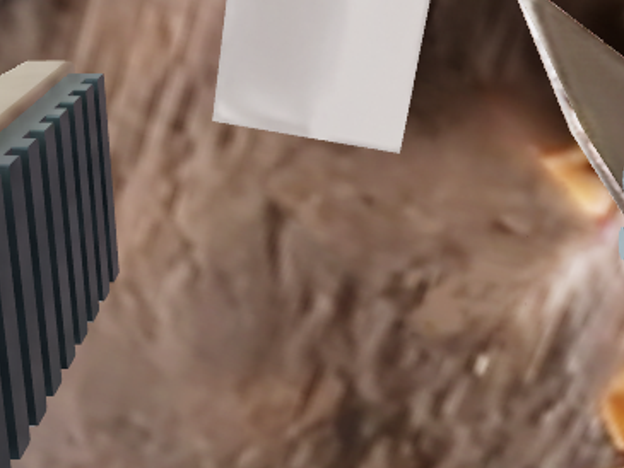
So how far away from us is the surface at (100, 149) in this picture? 9.6 cm
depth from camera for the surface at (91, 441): 18.2 cm
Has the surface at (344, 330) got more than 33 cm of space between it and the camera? Nope
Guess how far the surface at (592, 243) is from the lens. 16.7 cm
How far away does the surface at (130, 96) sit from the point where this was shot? 16.1 cm
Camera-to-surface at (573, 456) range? 18.1 cm
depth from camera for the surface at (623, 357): 17.4 cm
